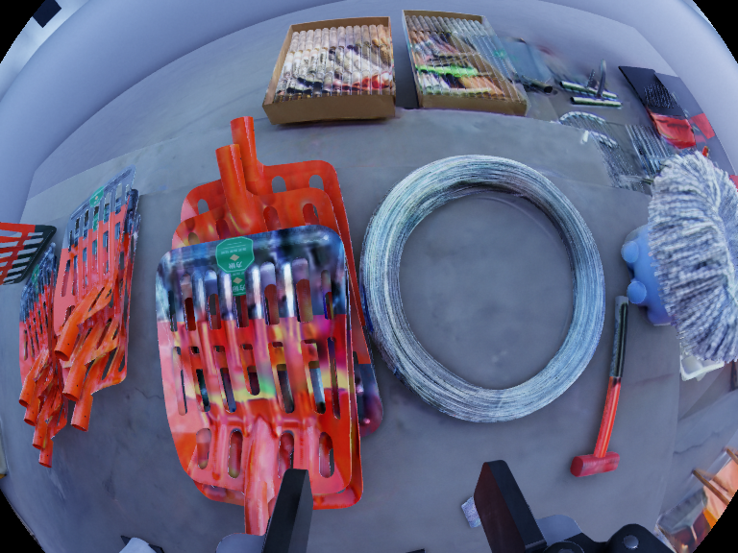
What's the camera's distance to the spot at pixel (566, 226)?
Approximately 43.3 cm
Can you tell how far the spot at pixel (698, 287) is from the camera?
Approximately 22.2 cm
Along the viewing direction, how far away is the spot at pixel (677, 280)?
Approximately 25.7 cm
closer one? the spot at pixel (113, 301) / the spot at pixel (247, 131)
The spot at pixel (247, 131)
